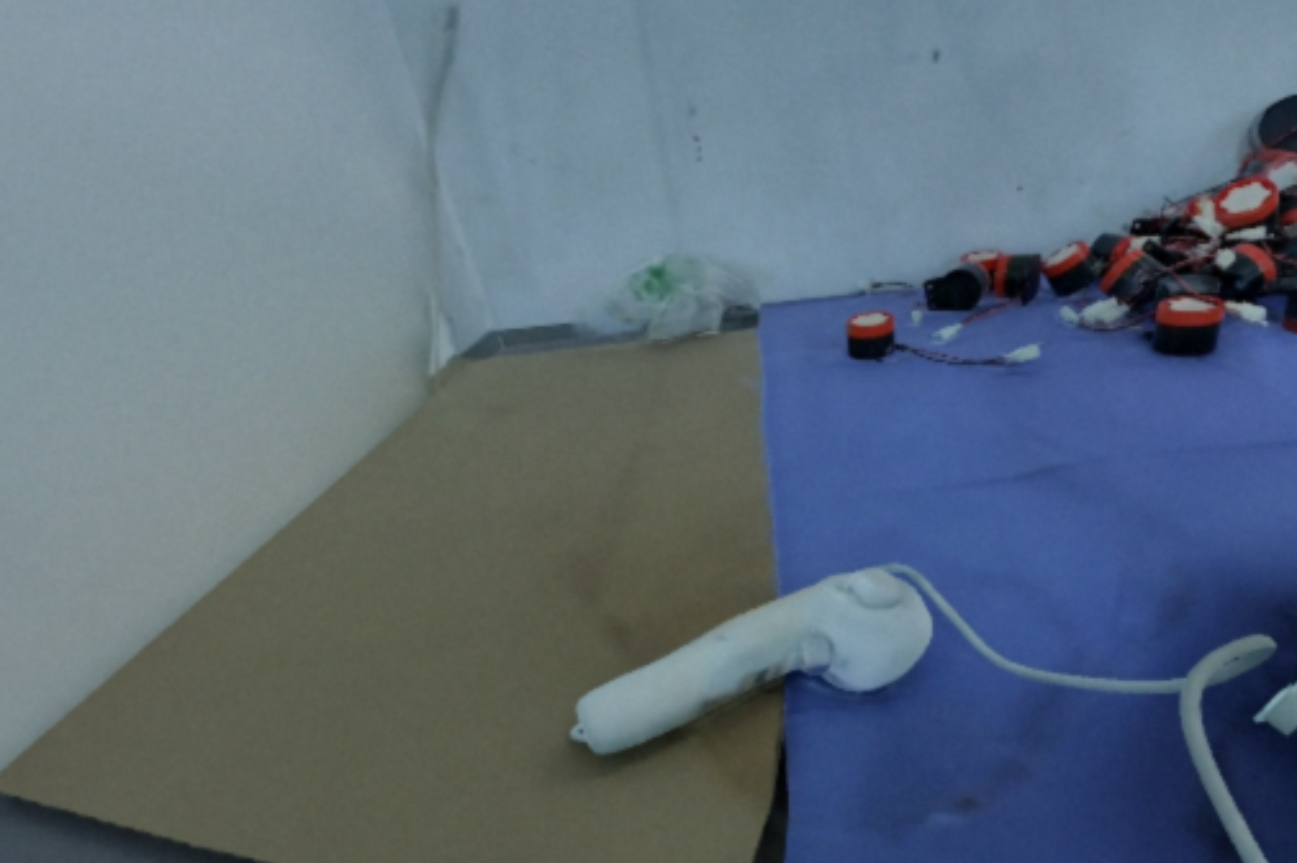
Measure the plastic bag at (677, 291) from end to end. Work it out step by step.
Real size ≈ 18.8 cm
Edge pixels: (603, 307), (742, 279)
Size in pixels = √((742 - 603)² + (307 - 279)²) = 142 px
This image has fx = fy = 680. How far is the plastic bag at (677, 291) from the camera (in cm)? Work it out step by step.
Distance = focal length × real size / size in pixels = 680 × 18.8 / 142 = 90.0 cm
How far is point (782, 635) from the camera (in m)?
0.349
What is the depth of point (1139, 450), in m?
0.516
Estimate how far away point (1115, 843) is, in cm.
27.6
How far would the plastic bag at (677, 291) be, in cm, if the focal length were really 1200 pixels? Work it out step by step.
Distance = focal length × real size / size in pixels = 1200 × 18.8 / 142 = 158.9 cm
